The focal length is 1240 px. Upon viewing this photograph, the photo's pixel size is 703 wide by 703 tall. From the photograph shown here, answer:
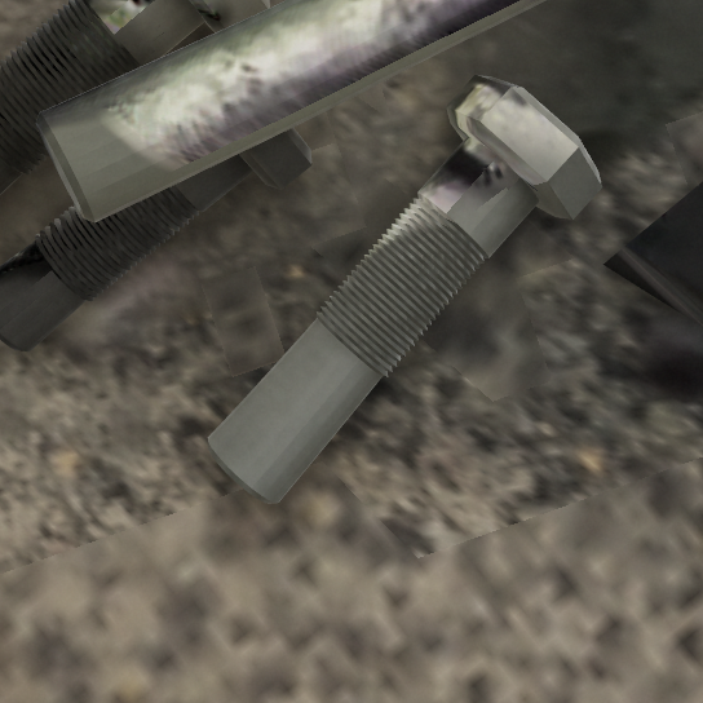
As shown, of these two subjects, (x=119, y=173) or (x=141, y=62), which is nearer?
(x=119, y=173)

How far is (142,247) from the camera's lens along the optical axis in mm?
563

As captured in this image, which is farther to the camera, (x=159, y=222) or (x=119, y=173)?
(x=159, y=222)

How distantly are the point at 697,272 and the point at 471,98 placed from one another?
0.12m

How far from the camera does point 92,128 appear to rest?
18.57 inches

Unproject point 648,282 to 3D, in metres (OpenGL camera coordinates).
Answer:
(0.137, 0.032, -0.570)

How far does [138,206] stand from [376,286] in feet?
0.37

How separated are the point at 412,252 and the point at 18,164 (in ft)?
0.60

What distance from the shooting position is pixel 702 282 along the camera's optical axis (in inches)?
20.99

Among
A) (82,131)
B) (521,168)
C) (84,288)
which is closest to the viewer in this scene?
(82,131)

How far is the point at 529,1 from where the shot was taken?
520 millimetres

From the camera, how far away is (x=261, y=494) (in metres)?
0.55

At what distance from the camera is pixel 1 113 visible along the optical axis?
21.58 inches

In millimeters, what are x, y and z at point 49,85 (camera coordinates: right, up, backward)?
(-134, 118, -549)

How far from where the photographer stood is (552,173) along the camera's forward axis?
523mm

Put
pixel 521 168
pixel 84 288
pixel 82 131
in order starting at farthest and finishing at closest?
pixel 84 288 → pixel 521 168 → pixel 82 131

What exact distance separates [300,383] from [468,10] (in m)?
0.17

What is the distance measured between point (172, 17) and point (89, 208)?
0.12 meters

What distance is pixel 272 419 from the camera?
546mm

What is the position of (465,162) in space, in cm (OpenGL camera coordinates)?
(5.0, 8.3, -54.2)

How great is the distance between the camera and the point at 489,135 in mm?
527

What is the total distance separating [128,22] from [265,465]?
0.20 metres

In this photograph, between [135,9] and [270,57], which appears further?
[135,9]
